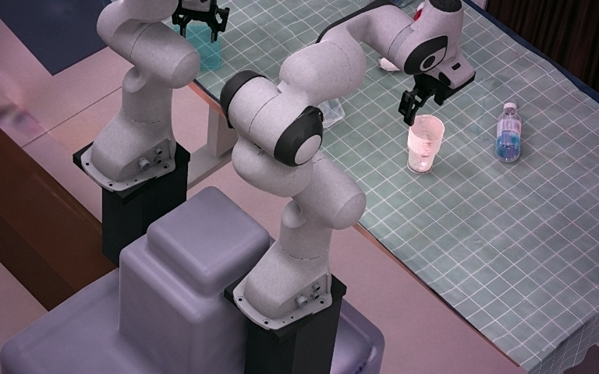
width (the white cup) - 8 cm.
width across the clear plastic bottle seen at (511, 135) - 5 cm.
